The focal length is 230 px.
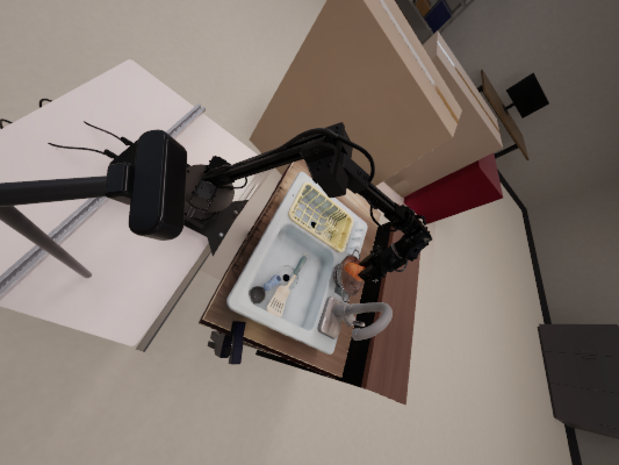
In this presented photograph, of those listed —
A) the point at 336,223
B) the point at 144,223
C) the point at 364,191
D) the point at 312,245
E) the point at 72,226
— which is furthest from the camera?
the point at 336,223

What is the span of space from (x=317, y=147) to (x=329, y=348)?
435mm

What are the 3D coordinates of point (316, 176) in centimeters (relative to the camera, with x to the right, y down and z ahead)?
(1.1, -7.6, 31.0)

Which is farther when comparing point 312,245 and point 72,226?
point 312,245

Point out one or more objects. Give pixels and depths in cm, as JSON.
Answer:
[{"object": "metal colander", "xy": [352, 284], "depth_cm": 60.8}, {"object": "pale blue sink", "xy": [325, 306], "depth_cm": 54.6}, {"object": "spatula", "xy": [281, 290], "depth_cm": 56.8}, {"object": "blue handled scoop", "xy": [253, 293], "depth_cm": 53.2}, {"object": "yellow dish rack", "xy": [339, 237], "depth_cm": 63.3}]

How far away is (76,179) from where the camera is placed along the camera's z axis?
0.614ft

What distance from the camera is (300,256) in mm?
627

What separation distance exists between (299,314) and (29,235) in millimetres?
459

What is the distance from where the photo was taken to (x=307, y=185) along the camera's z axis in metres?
0.632

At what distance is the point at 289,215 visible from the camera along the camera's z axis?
1.862ft

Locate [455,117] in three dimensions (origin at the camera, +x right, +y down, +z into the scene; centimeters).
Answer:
(69.3, -53.9, 103.1)

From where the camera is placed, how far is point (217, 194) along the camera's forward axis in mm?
495

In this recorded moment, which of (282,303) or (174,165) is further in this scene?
(282,303)

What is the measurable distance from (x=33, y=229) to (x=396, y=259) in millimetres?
525

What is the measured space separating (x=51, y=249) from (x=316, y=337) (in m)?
0.438

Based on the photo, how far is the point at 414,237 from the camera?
0.453 metres

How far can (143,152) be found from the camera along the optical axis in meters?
0.198

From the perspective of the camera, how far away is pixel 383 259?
0.510m
